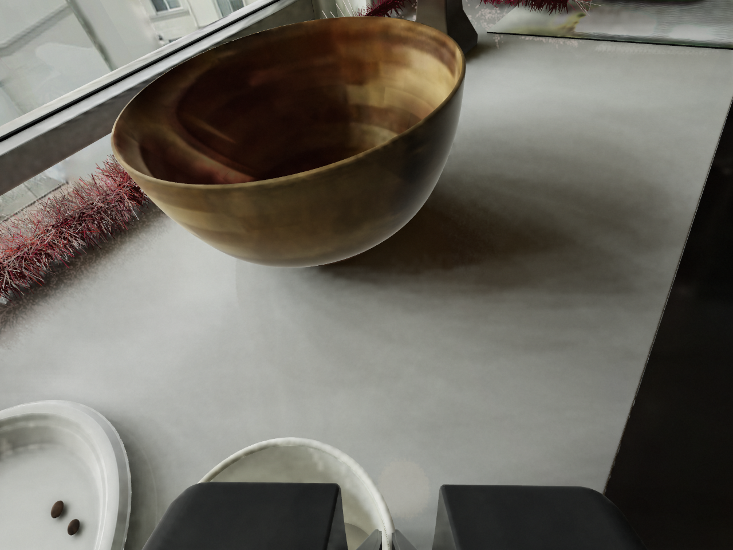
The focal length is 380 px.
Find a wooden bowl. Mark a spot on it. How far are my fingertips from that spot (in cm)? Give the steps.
Where the fingertips would meet: pixel (386, 540), depth ≈ 13.7 cm
Wooden bowl: pixel (373, 129), depth ≈ 46.6 cm
Forward = object depth - fingertip depth = 46.6 - 13.7 = 32.9 cm
Right of the fingertips ≈ 0.1 cm
Down from the fingertips ≈ -27.4 cm
Straight-line distance = √(forward² + right² + down²) = √(32.9² + 0.1² + (-27.4)²) = 42.8 cm
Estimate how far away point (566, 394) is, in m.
0.267
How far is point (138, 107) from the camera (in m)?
0.351
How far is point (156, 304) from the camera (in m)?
0.383
